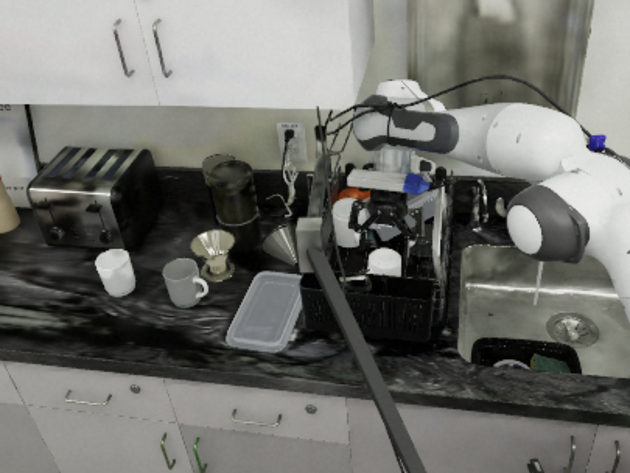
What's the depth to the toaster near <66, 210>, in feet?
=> 5.6 feet
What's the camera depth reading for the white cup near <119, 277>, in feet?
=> 5.2 feet
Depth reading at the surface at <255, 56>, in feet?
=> 4.1 feet
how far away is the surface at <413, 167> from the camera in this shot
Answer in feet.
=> 4.3 feet
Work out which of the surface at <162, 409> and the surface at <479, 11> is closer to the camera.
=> the surface at <479, 11>
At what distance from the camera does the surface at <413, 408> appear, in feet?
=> 4.5 feet
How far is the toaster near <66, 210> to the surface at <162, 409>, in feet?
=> 1.8 feet
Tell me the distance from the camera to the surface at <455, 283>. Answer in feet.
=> 5.1 feet
